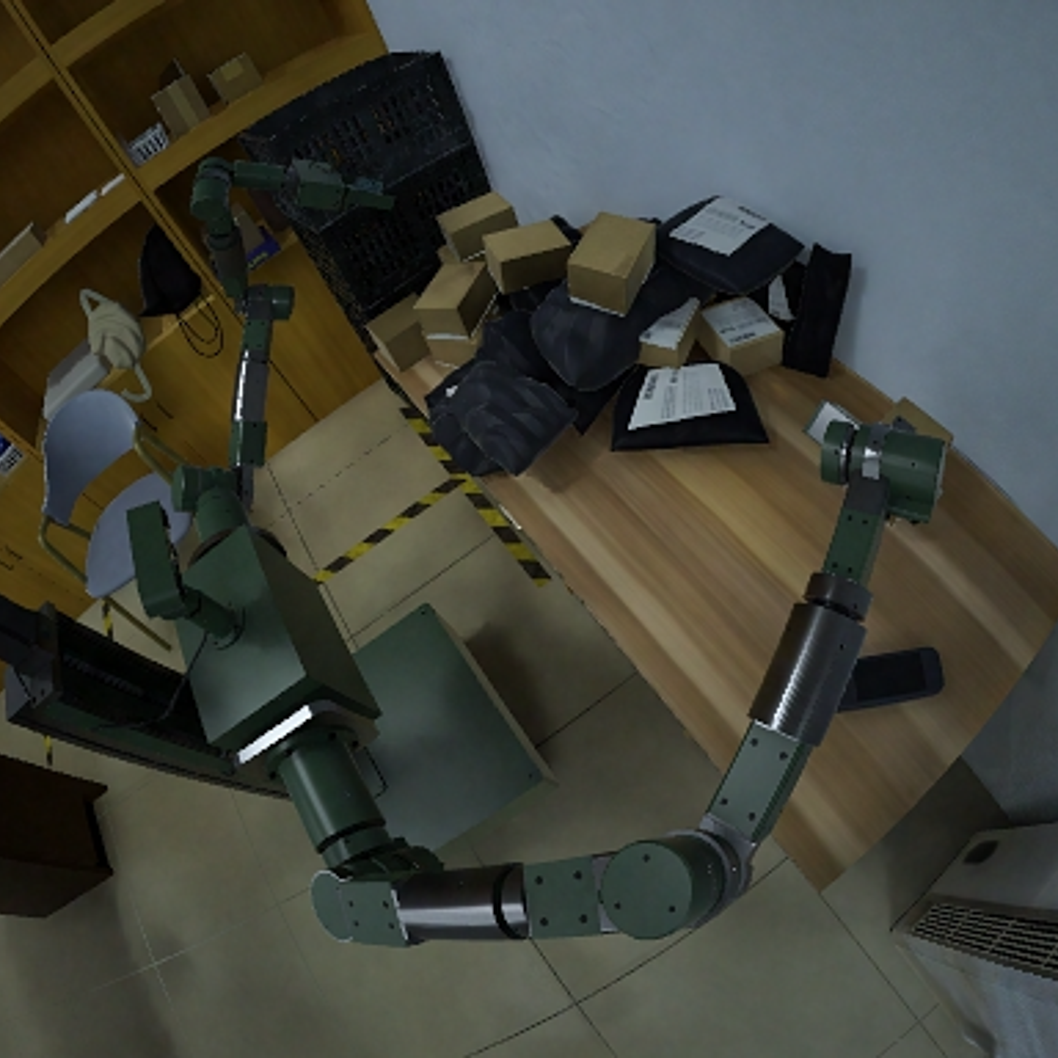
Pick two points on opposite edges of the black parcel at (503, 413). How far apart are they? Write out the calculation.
Actual size ~ 12.7 cm
Edge pixels: (477, 446), (532, 380)
Size in the image = sqrt((532 - 477)**2 + (446 - 380)**2) = 86 px
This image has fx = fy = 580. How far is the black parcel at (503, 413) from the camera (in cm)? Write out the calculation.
Depth = focal length * actual size / size in the image = 580 * 12.7 / 86 = 85.7 cm
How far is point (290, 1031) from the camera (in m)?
1.107
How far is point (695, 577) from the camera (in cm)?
71.4
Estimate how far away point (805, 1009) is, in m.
0.837
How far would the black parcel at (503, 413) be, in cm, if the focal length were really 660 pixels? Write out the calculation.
Depth = focal length * actual size / size in the image = 660 * 12.7 / 86 = 97.5 cm
